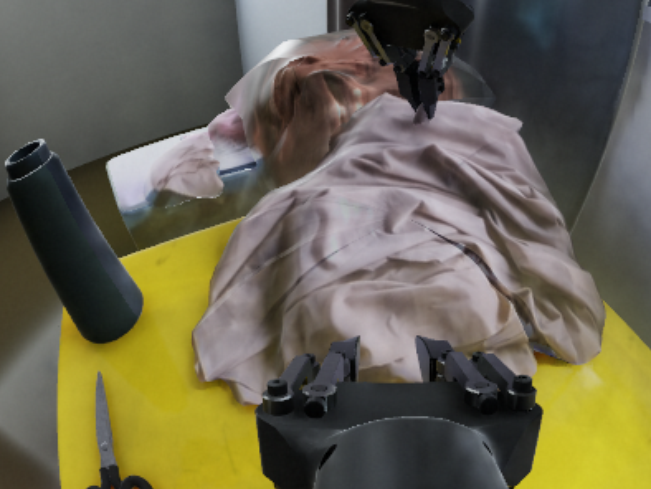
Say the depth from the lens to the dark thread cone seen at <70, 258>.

about 256 mm

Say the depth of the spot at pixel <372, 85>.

about 451 mm

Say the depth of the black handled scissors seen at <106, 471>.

about 216 mm

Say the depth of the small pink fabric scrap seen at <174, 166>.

about 475 mm

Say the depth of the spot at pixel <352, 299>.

about 264 mm

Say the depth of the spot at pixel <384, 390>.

about 128 mm

